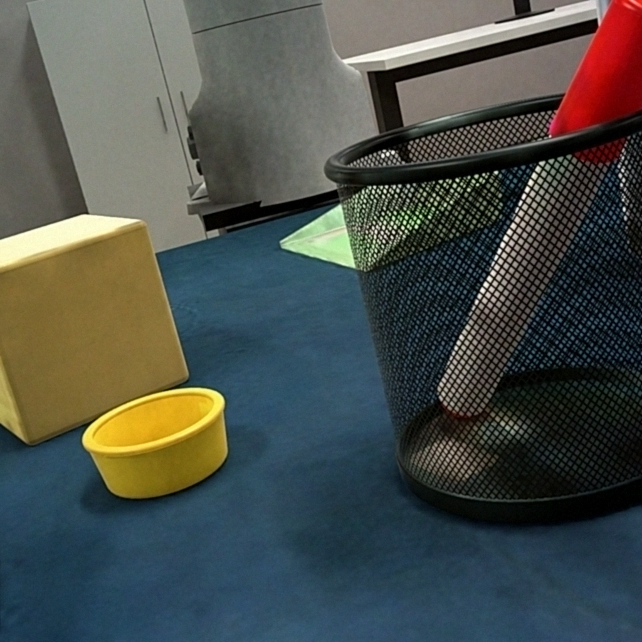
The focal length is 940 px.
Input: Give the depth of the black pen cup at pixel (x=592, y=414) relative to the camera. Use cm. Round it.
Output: Approx. 28 centimeters
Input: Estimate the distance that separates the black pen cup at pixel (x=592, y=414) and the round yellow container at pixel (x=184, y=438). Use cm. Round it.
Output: Approx. 12 centimeters
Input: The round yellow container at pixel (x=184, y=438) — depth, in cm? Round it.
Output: Approx. 29 centimeters
